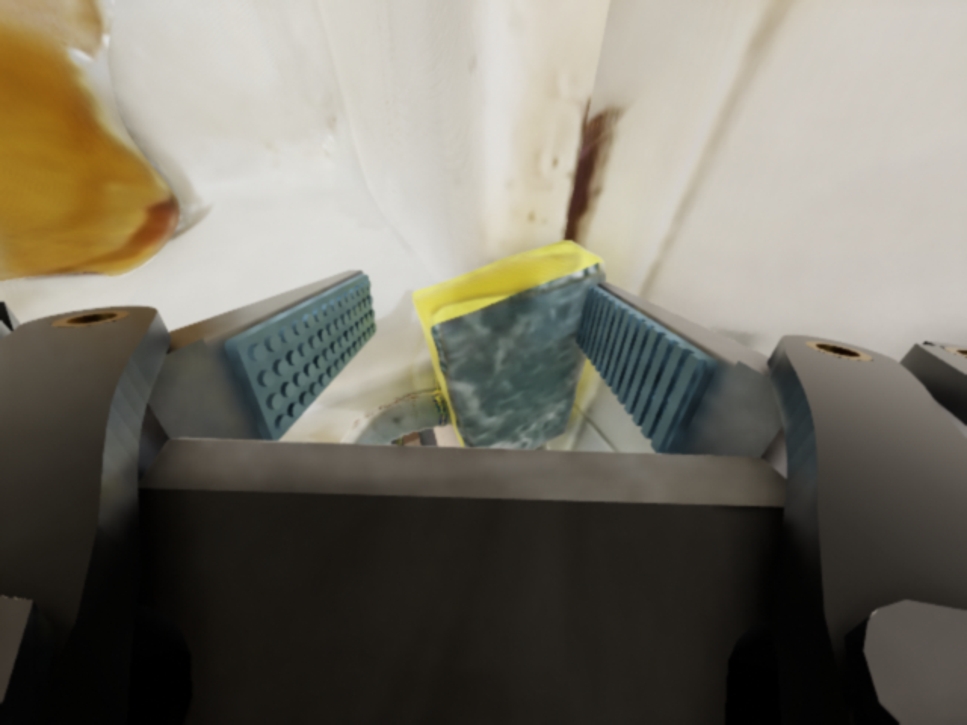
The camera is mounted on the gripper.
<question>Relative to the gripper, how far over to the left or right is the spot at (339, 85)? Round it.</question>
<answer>11 cm left</answer>
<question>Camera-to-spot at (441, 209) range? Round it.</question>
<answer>Approx. 12 cm</answer>
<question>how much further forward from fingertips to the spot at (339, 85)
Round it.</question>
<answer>Approx. 20 cm</answer>
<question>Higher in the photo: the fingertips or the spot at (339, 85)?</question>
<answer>The spot at (339, 85)</answer>
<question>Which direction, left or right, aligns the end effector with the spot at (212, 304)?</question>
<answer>Left</answer>
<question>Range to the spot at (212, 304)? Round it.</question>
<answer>Approx. 17 cm</answer>
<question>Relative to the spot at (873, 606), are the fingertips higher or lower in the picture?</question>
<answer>Higher</answer>
